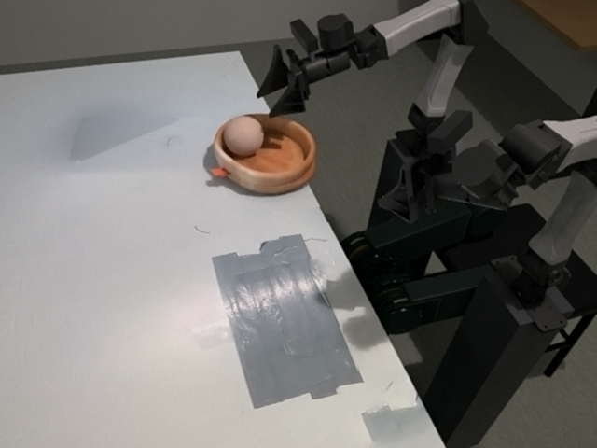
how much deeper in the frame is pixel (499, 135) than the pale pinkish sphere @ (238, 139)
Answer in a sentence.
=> Pixel (499, 135) is 158cm farther back.
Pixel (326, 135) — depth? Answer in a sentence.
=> The depth is 271cm.
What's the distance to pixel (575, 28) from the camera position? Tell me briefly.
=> Looks like 207cm.
